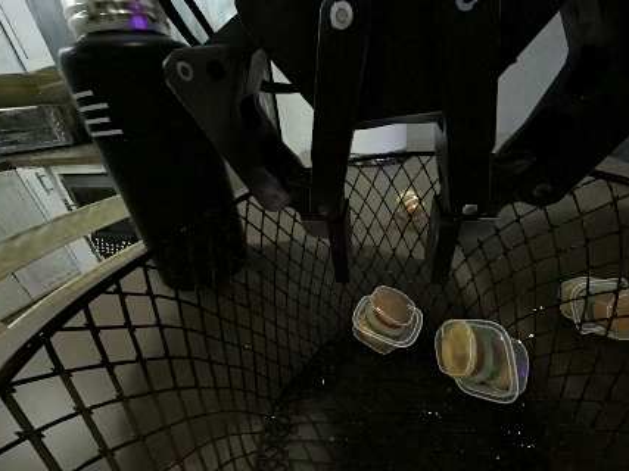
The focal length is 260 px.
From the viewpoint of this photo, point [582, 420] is 12.5 centimeters away.
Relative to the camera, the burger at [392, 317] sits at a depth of 14.7 centimeters.
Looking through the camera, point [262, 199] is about 10.2 centimeters away.
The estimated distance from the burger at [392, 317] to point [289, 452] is 8.3 centimeters.
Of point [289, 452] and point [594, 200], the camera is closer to point [289, 452].
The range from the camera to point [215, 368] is 17.0 centimeters.
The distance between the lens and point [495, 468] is 11.1 centimeters.
